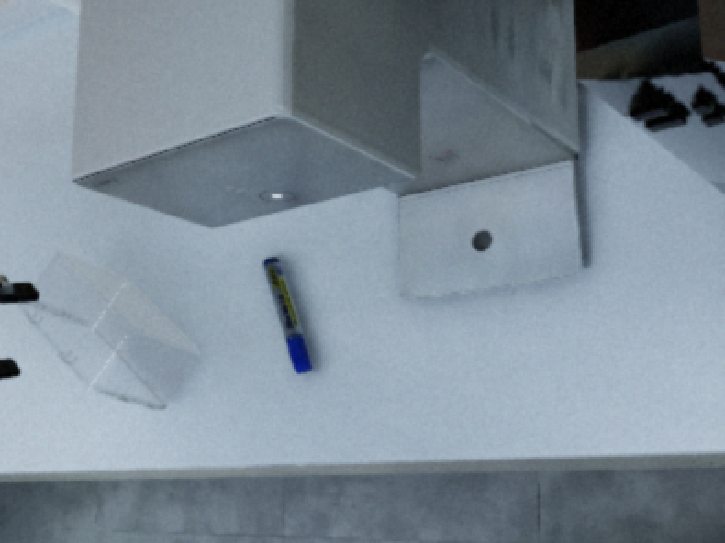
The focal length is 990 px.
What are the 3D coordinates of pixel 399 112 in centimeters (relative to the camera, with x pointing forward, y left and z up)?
(60.7, -2.2, 9.6)

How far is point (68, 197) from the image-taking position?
126.0 cm

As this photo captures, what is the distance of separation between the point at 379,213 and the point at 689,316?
324 mm

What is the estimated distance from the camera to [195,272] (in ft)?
3.605

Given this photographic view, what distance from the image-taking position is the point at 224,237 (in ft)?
3.548

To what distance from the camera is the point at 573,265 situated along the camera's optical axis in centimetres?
80.2

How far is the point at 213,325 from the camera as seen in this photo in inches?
42.00

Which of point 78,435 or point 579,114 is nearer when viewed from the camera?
point 579,114

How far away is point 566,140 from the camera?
2.643ft

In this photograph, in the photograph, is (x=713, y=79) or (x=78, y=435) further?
(x=78, y=435)

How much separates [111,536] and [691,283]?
1.909m

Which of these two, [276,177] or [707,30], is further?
[276,177]

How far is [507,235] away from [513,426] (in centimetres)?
16.3

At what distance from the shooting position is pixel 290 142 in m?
0.556

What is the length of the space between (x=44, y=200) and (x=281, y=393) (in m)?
0.488

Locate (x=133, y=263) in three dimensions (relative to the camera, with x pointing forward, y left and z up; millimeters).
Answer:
(1164, 266, 9)

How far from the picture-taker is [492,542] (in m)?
1.754

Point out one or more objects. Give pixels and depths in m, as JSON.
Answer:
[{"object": "light grey plate", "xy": [540, 219], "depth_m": 0.829}, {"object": "marker", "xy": [276, 266], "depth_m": 1.009}, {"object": "clear plastic container", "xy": [72, 318], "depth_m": 1.020}]
